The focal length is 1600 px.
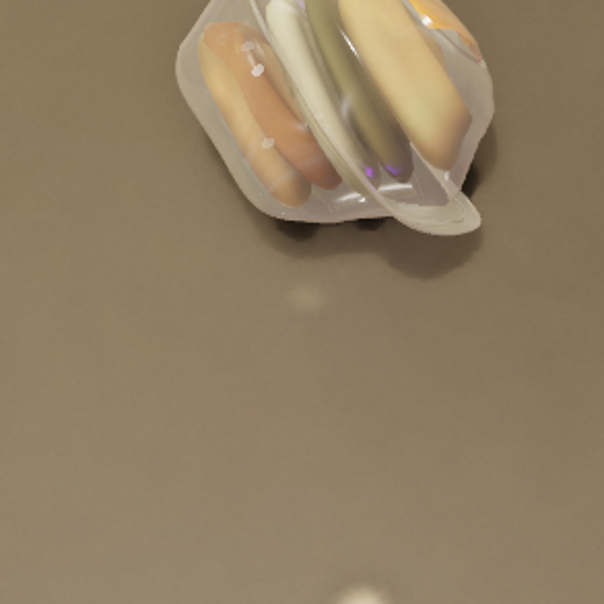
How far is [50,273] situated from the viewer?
20.4 centimetres

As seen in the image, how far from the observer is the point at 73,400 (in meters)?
0.20

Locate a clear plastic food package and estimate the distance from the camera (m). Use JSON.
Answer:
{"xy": [376, 106], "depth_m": 0.179}

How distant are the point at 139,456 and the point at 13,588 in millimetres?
21

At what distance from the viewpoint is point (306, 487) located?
0.19 metres

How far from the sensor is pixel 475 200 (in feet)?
0.68

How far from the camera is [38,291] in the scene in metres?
0.20

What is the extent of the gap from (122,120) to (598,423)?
7.5 cm

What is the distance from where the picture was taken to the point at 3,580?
0.19 metres

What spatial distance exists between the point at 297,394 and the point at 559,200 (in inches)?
1.71

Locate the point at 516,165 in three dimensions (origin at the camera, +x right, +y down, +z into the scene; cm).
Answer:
(2.8, -1.8, 21.0)

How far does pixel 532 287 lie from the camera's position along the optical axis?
20.2cm

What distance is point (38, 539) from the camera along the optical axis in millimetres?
189

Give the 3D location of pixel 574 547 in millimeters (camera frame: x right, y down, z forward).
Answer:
(32, 29, 186)

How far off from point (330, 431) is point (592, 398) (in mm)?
32
